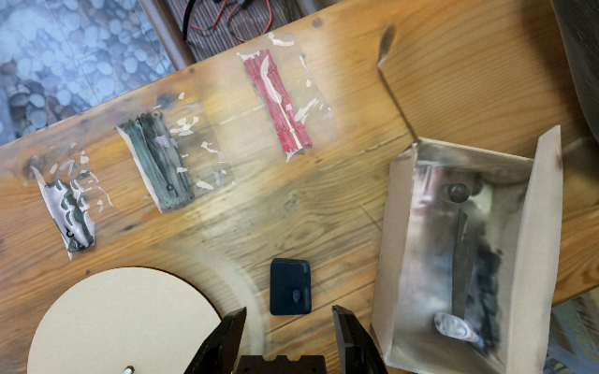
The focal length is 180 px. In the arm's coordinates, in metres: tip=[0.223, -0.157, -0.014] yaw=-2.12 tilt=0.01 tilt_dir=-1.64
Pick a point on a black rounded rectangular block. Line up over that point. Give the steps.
Black rounded rectangular block: at (292, 282)
Where the gripper would land: (292, 280)
Offset right in the image ~ 0.000 m
Offset up in the image ~ -0.002 m
Image right, in the arm's axes = (cos(yaw), sin(yaw)) = (cos(-2.12), sin(-2.12)) = (-0.522, -0.853)
Image up, in the arm's axes = (-sin(yaw), cos(yaw)) = (0.853, -0.522)
Move = offset right * image right + offset up * image up = 0.000 * (-0.522, -0.853) + (-0.002) * (0.853, -0.522) = (-0.002, 0.001) m
Goal = tip + move = (0.223, -0.157) + (-0.002, 0.001) = (0.221, -0.156) m
Length of the move = sqrt((-0.002)**2 + 0.001**2) = 0.002 m
Lined up already (within 0.02 m)? 0.002 < 0.02, so yes
